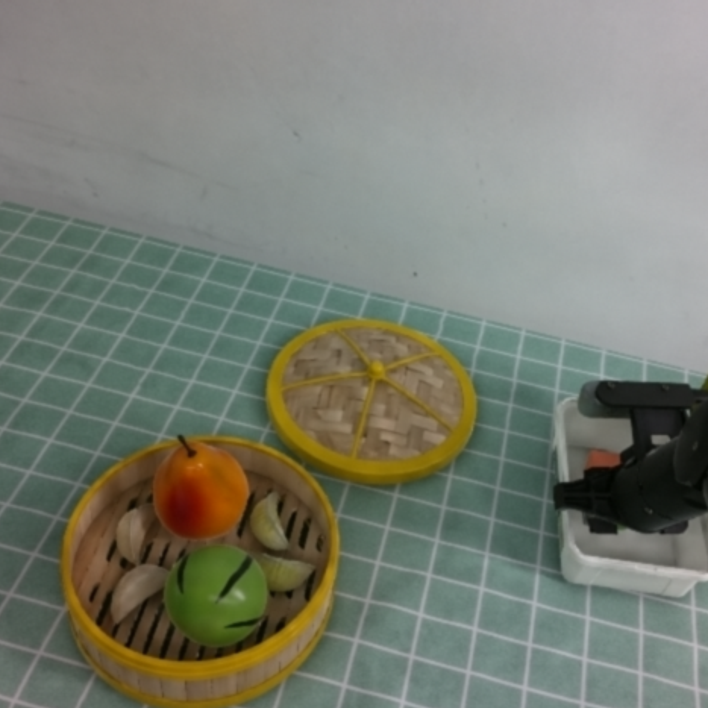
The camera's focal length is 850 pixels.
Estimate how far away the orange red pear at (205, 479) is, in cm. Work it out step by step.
Actual span ≈ 7.8 cm
Endpoints: (177, 536), (221, 449)
Span in pixels = √((221 − 177)² + (536 − 449)²) = 97 px
Distance from the camera = focal length × actual span ÷ span in pixels = 850 × 7.8 ÷ 97 = 68.4 cm
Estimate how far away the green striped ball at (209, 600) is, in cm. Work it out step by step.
Actual span ≈ 7.3 cm
Endpoints: (180, 630), (253, 558)
Span in pixels = √((253 − 180)² + (630 − 558)²) = 103 px
Distance from the camera = focal length × actual span ÷ span in pixels = 850 × 7.3 ÷ 103 = 60.2 cm
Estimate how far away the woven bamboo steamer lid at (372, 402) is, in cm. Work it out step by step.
Actual span ≈ 21.5 cm
Endpoints: (266, 402), (475, 402)
Span in pixels = 475 − 266 = 209 px
Distance from the camera = focal length × actual span ÷ span in pixels = 850 × 21.5 ÷ 209 = 87.4 cm
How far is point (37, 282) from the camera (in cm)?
96.6
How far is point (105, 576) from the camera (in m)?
0.690
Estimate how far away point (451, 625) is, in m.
0.725
